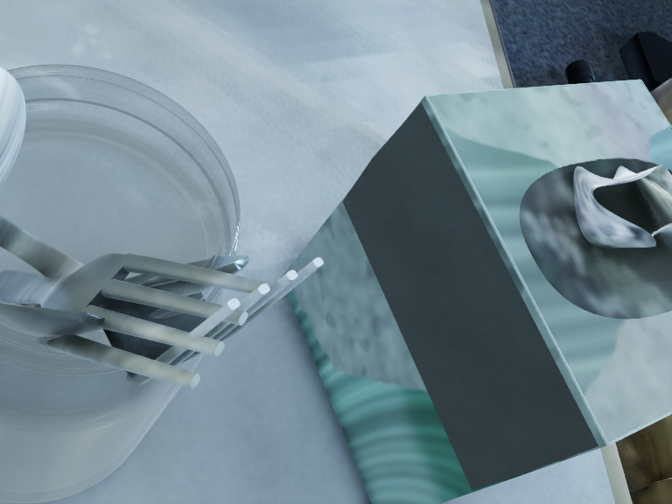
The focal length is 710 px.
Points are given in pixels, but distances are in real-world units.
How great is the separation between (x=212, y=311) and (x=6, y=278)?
0.14 metres

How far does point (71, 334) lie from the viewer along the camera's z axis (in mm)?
129

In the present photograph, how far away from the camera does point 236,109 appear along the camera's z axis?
35.3cm

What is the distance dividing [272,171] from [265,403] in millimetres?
116

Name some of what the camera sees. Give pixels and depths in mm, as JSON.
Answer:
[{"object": "tissue", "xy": [651, 182], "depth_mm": 228}]

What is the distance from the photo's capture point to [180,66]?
0.35m

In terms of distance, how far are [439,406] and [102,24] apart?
0.798ft

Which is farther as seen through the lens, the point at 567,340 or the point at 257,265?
the point at 257,265

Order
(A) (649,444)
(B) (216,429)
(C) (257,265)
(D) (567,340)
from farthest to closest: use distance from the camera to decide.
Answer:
(A) (649,444) → (C) (257,265) → (B) (216,429) → (D) (567,340)

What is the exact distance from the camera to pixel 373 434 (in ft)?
0.90

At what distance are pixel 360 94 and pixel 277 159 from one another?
76mm

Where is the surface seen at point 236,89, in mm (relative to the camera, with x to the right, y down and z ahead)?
(-50, -82, 360)

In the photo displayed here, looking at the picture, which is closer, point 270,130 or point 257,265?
point 257,265

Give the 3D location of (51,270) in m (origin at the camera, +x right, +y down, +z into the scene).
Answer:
(-0.076, 0.005, 0.189)

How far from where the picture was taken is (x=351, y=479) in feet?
0.94

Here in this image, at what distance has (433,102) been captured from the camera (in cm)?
21.6

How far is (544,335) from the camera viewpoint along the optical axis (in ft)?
0.63

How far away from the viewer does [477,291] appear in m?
0.21
